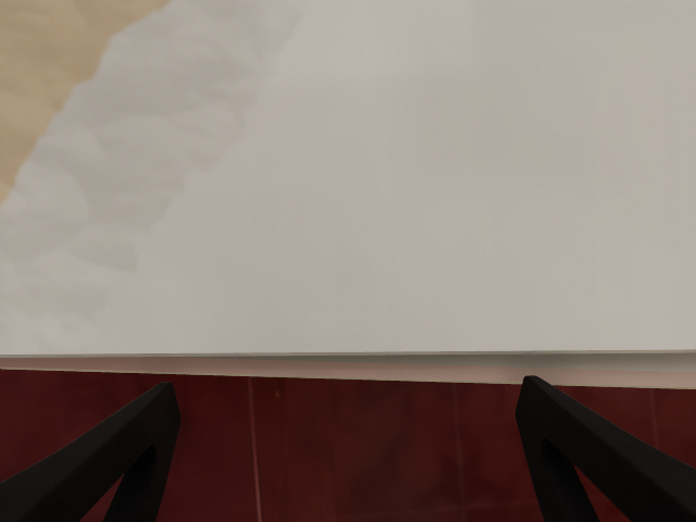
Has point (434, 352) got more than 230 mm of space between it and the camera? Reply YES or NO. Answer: NO.
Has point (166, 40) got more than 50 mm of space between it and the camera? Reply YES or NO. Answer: YES.
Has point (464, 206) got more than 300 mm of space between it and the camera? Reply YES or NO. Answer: NO.
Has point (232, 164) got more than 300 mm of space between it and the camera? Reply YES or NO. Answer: NO.
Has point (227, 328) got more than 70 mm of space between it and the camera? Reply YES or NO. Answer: YES.
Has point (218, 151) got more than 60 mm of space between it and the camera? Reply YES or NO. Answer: YES.
